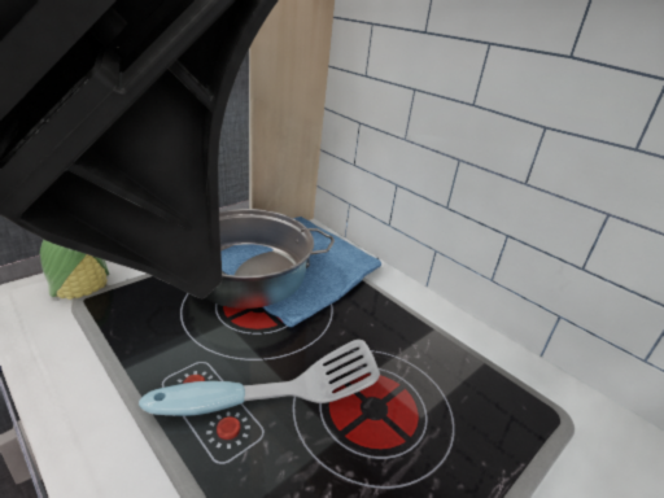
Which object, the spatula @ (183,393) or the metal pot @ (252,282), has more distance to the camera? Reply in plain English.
Between the spatula @ (183,393) and the metal pot @ (252,282), the object deeper in the scene is the metal pot.
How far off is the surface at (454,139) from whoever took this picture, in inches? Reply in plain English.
The surface at (454,139) appears at a camera distance of 11.9 inches.
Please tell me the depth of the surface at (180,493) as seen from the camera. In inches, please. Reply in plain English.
The range from the camera to the surface at (180,493) is 7.7 inches.
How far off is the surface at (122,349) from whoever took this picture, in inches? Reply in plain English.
The estimated depth of the surface at (122,349) from the camera is 10.4 inches.
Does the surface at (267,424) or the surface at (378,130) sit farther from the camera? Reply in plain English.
In this photo, of the surface at (267,424) and the surface at (378,130), the more distant one is the surface at (378,130).
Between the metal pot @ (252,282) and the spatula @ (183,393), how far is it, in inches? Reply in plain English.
In the real scene, the spatula @ (183,393) and the metal pot @ (252,282) are separated by 3.3 inches, point to point.
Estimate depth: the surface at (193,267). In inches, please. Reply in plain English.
In camera coordinates, the surface at (193,267) has a depth of 6.7 inches.
